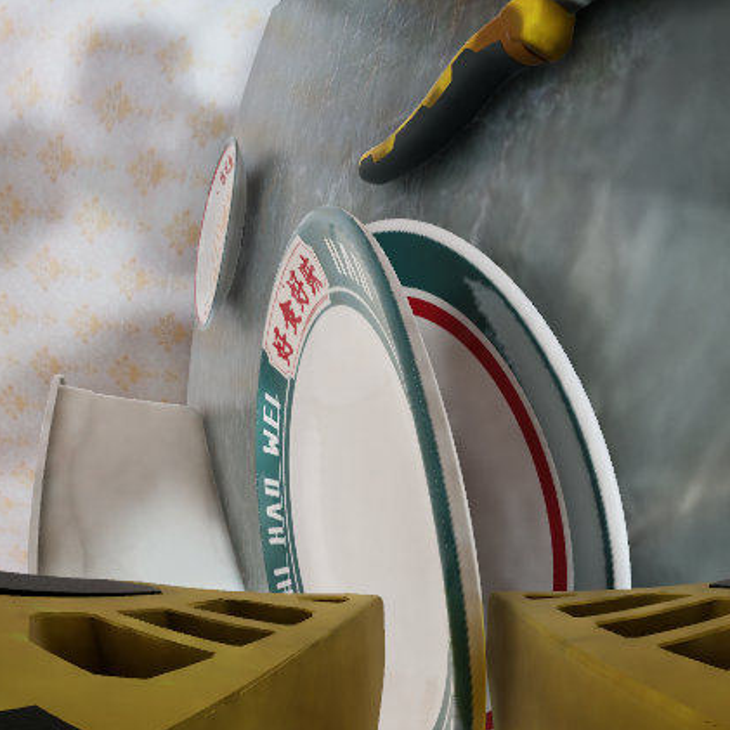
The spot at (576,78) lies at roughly 8.8 centimetres from the camera.
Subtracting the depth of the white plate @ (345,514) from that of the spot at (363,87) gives 5.9 centimetres.
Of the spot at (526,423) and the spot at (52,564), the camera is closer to the spot at (526,423).
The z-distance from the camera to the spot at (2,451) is 59.1 centimetres.
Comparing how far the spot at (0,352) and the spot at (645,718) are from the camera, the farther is the spot at (0,352).
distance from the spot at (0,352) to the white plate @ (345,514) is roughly 65.2 centimetres
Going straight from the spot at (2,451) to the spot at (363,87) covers 76.5 centimetres.
